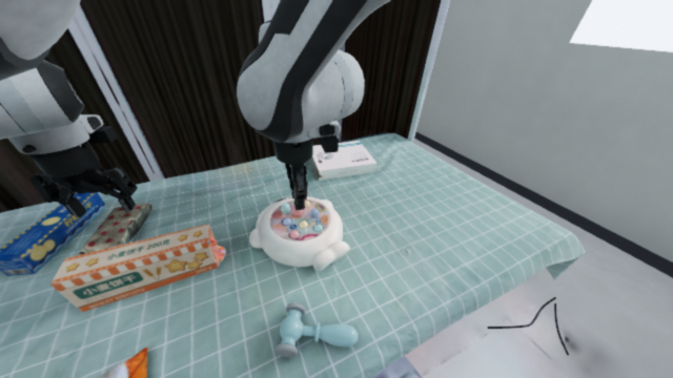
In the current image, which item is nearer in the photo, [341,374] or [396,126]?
[341,374]

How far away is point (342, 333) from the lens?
368mm

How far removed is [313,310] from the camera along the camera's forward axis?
0.426m

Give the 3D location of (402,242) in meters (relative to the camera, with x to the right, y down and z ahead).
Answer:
(0.159, 0.129, 0.564)

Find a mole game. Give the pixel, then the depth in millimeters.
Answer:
(278, 225), 528 millimeters

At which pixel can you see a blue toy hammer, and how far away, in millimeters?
(293, 328), 368 millimeters

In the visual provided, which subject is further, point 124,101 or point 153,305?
point 124,101

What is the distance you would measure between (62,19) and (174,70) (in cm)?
83.9

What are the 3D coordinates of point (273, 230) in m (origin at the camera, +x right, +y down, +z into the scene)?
(-0.138, 0.092, 0.515)

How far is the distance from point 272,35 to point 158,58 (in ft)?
2.395

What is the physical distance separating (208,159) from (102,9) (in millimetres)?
484

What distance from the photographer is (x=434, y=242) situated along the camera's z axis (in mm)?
567

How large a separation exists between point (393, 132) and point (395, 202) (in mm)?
520

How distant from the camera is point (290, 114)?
252 millimetres

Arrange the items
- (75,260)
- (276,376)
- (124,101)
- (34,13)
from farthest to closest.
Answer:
(124,101)
(75,260)
(276,376)
(34,13)

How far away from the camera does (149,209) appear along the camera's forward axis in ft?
1.961

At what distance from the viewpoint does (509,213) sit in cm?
66.3

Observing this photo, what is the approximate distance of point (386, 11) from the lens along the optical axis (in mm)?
917

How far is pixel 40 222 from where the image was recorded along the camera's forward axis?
0.502 metres
